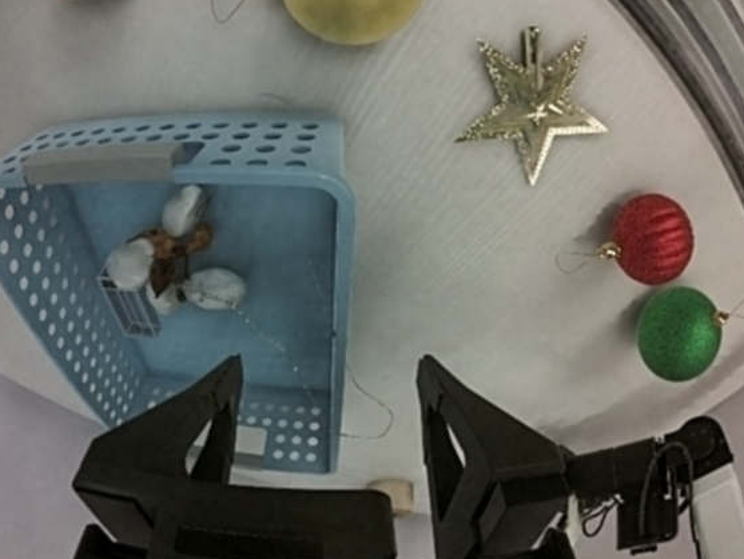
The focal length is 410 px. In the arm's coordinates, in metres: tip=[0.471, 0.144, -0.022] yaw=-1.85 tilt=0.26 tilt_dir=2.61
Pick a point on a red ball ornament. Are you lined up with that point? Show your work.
Red ball ornament: at (664, 226)
Where the gripper would land: (336, 294)
Offset right in the image ≈ 0.186 m
Offset up in the image ≈ 0.030 m
Image right, in the arm's axes = (cos(yaw), sin(yaw)) = (cos(-1.85), sin(-1.85)) = (-0.276, -0.961)
Image up, in the arm's axes = (-sin(yaw), cos(yaw)) = (0.961, -0.276)
Move = offset right × image right + offset up × image up = 0.186 × (-0.276, -0.961) + 0.030 × (0.961, -0.276) = (-0.023, -0.187) m
New position = tip + move = (0.471, 0.144) + (-0.023, -0.187) = (0.448, -0.043) m
Distance to move = √((-0.023)² + (-0.187)²) = 0.188 m
Lined up (within 0.02 m)? 0.188 ≥ 0.02, so no
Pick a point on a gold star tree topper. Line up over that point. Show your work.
Gold star tree topper: at (525, 94)
Where the gripper would land: (336, 294)
Offset right in the image ≈ 0.092 m
Offset up in the image ≈ 0.077 m
Image right, in the arm's axes = (cos(yaw), sin(yaw)) = (cos(-1.85), sin(-1.85)) = (-0.276, -0.961)
Image up, in the arm's axes = (-sin(yaw), cos(yaw)) = (0.961, -0.276)
Move = offset right × image right + offset up × image up = 0.092 × (-0.276, -0.961) + 0.077 × (0.961, -0.276) = (0.049, -0.110) m
New position = tip + move = (0.471, 0.144) + (0.049, -0.110) = (0.520, 0.034) m
Distance to move = √(0.049² + (-0.110)²) = 0.120 m
Lined up to begin with (within 0.02 m)? 0.120 ≥ 0.02, so no
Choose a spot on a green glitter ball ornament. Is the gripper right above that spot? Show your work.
Green glitter ball ornament: at (671, 348)
Where the gripper would land: (336, 294)
Offset right in the image ≈ 0.248 m
Offset up in the image ≈ -0.062 m
Image right, in the arm's axes = (cos(yaw), sin(yaw)) = (cos(-1.85), sin(-1.85)) = (-0.276, -0.961)
Image up, in the arm's axes = (-sin(yaw), cos(yaw)) = (0.961, -0.276)
Move = offset right × image right + offset up × image up = 0.248 × (-0.276, -0.961) + (-0.062) × (0.961, -0.276) = (-0.128, -0.221) m
New position = tip + move = (0.471, 0.144) + (-0.128, -0.221) = (0.343, -0.077) m
Distance to move = √((-0.128)² + (-0.221)²) = 0.255 m
Lined up (within 0.02 m)? 0.255 ≥ 0.02, so no
